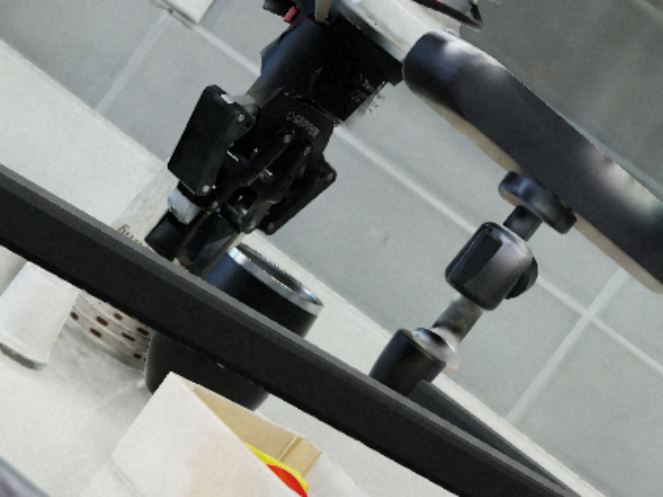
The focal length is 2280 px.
The camera sees point <585, 110> at a depth of 1.70 m.
In camera coordinates, point <659, 44> has a depth of 1.69 m.
From the lens, point <224, 22> is about 1.77 m away.
Point <104, 21> lies at roughly 1.79 m from the camera.
Depth comparison of point <57, 395> and point <317, 276>: the farther is point <317, 276>.
Between point <224, 22> and point <57, 395>, the distance is 0.51 m.
